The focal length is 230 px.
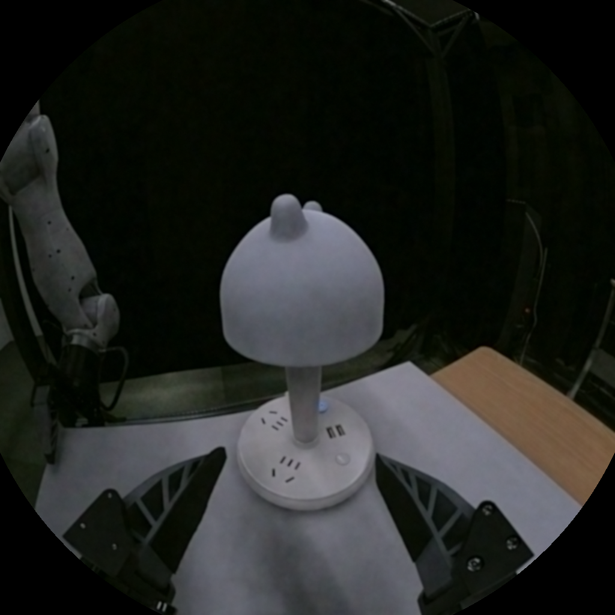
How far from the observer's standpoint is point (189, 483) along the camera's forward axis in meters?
0.067

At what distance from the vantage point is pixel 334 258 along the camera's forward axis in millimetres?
88

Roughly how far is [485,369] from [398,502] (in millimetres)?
368

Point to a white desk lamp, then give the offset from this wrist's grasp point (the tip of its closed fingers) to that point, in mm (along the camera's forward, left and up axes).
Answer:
[300, 267], offset (-17, -2, 100)

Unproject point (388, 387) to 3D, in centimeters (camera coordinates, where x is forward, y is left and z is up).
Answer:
(27.3, -10.3, -10.1)

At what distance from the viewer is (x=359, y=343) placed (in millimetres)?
96

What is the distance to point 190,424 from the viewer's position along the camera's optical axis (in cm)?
21.0

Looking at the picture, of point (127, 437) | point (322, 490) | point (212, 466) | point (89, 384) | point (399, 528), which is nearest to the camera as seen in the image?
point (399, 528)

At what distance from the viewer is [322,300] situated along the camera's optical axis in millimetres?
84

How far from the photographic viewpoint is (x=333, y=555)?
0.321 ft

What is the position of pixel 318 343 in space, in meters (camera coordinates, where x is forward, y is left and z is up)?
(0.089, -0.004, -0.014)

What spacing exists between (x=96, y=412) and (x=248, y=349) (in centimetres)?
30.7

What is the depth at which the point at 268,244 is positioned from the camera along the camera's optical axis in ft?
0.295

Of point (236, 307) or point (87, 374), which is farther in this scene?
point (87, 374)

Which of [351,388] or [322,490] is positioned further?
[351,388]

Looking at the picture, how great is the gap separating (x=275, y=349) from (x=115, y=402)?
32.4 centimetres

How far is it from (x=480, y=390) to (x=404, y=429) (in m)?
0.174

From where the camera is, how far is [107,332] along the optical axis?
0.277 meters
